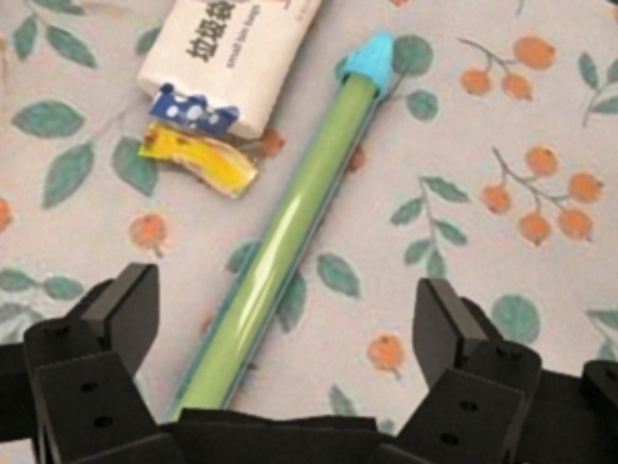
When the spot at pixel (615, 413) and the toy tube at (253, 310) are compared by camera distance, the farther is the toy tube at (253, 310).
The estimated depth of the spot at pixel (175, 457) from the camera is 2.5 inches.
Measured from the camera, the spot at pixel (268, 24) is 13.4 inches away.
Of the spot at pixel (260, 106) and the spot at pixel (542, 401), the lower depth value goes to the spot at pixel (542, 401).
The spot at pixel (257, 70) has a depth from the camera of 13.1 inches.
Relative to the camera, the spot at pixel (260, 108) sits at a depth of 13.1 inches.
